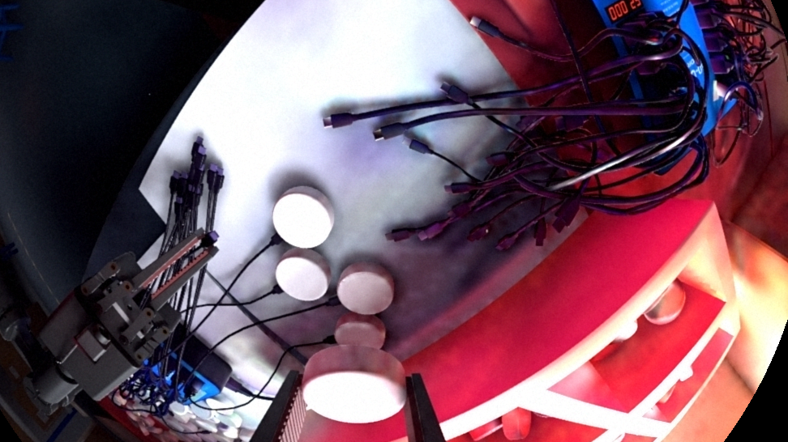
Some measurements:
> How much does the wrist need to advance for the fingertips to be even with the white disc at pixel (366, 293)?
4.8 inches
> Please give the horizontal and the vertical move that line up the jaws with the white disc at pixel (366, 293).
right 0.1 inches, up 0.3 inches
